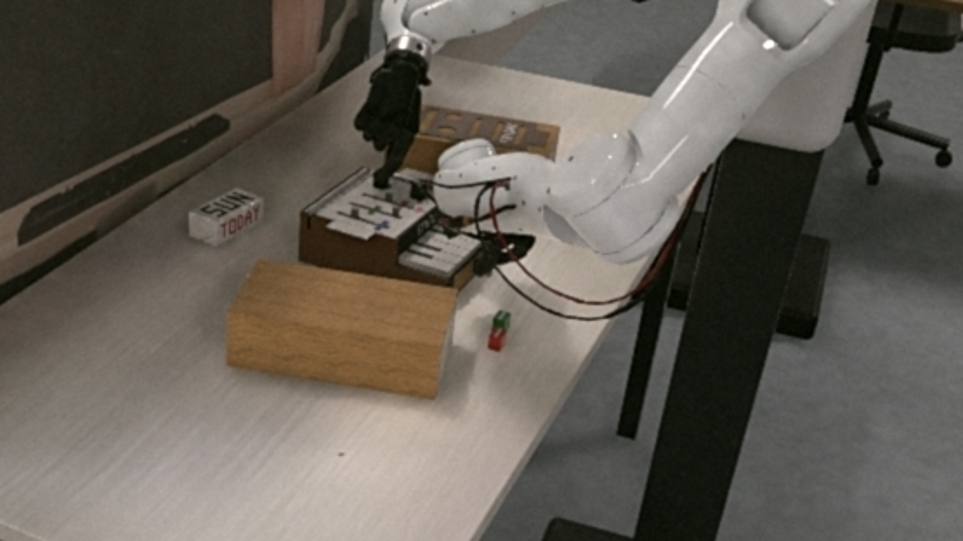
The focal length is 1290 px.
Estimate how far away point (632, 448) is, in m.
2.851
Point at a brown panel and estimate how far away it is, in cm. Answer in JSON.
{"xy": [514, 125], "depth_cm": 215.6}
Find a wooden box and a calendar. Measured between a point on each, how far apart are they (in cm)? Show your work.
Wooden box: at (320, 326), depth ≈ 157.4 cm
Calendar: at (214, 231), depth ≈ 188.3 cm
Difference in the image plane ≈ 23.8 cm
Depth difference = 188.3 - 157.4 = 30.9 cm
Distance = √(difference in the image plane² + depth difference²) = √(23.8² + 30.9²) = 39.0 cm
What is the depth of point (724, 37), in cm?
130.0
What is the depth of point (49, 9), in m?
1.689
